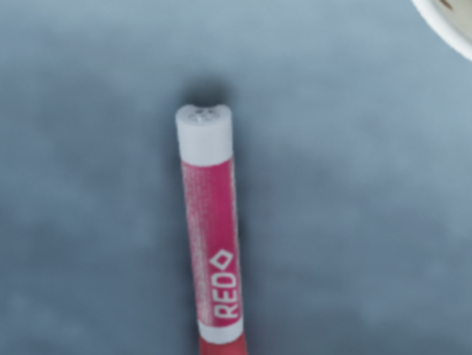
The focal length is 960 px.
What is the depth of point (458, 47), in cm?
20.9
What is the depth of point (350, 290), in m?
0.366
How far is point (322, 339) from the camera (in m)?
0.379
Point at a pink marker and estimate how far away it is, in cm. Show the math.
Pixel: (210, 187)
Edge pixels: (188, 226), (237, 221)
Apparent span = sqrt((237 - 188)^2 + (226 - 221)^2) = 49 px
Real span: about 1.7 cm
Distance = focal length * real span / apparent span = 960 * 1.7 / 49 = 33.3 cm
